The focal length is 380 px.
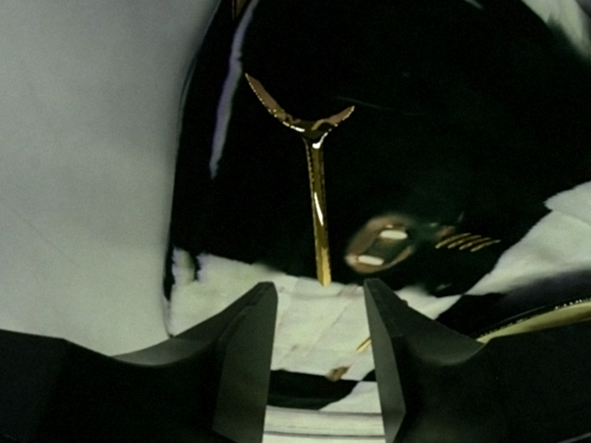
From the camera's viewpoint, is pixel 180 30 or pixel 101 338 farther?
pixel 101 338

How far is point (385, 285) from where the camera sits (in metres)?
0.128

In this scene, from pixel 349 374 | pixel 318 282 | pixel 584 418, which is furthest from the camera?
pixel 349 374

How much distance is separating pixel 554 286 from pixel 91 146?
0.837ft

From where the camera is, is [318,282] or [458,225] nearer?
[458,225]

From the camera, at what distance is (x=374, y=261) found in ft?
0.566

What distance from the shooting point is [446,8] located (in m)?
0.079

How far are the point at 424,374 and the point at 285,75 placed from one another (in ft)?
0.270

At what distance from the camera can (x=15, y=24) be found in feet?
0.319

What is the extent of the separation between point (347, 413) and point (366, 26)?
46.0 cm

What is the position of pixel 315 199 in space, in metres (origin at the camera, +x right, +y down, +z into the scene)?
(0.007, -0.008, 0.140)

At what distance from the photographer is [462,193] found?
0.137m

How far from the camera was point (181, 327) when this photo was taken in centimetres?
23.6

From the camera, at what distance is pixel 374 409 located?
37.6cm

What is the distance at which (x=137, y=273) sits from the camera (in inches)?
8.25

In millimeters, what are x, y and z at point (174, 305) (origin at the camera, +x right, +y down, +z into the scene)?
(-72, 50, 214)

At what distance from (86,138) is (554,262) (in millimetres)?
228
